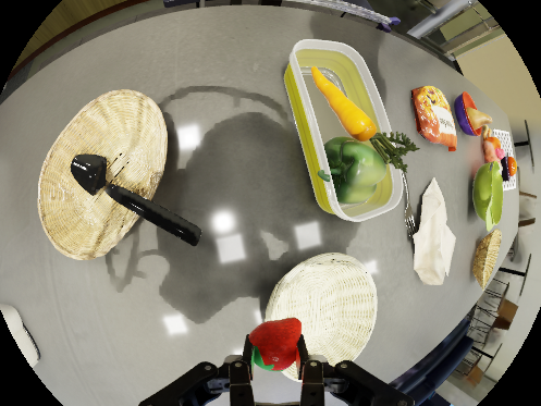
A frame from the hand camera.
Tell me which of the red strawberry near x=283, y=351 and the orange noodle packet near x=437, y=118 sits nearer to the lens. the red strawberry
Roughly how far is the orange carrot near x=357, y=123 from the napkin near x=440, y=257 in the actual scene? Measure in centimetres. about 34.4 centimetres
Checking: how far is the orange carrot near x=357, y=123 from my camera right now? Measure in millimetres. about 221 millimetres
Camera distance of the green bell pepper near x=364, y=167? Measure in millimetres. about 193 millimetres
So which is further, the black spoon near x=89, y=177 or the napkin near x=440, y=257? the napkin
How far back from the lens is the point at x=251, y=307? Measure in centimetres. about 25.2 centimetres
